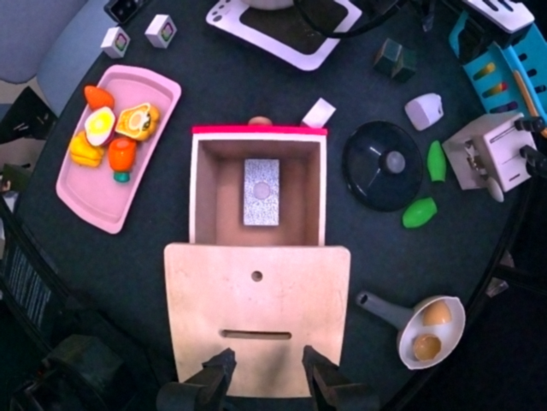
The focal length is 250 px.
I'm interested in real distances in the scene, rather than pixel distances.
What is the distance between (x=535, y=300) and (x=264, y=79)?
48.7cm

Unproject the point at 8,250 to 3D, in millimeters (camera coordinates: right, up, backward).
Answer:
(-525, -89, -291)

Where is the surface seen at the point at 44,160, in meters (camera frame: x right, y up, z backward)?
(-0.385, 0.075, -0.291)

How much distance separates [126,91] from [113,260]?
240 mm

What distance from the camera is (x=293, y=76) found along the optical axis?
0.295 metres

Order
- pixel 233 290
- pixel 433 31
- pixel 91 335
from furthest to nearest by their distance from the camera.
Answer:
pixel 433 31 > pixel 91 335 > pixel 233 290

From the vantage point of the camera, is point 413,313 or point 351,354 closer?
point 413,313

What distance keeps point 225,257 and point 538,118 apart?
0.303 metres

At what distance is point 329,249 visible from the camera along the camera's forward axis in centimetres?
18.6

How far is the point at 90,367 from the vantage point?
0.650 feet

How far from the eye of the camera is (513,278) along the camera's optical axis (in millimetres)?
234

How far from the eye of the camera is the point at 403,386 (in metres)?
0.298

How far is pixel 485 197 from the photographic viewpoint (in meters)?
0.299

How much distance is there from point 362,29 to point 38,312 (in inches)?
24.03

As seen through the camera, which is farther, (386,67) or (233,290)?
(386,67)

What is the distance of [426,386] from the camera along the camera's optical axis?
0.926 feet

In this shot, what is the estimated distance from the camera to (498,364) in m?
0.190

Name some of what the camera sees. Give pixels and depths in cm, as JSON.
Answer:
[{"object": "green tapered toy", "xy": [412, 214], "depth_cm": 28.9}, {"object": "black round pot lid", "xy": [384, 153], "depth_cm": 28.0}, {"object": "teal-green block", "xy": [388, 54], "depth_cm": 25.7}]
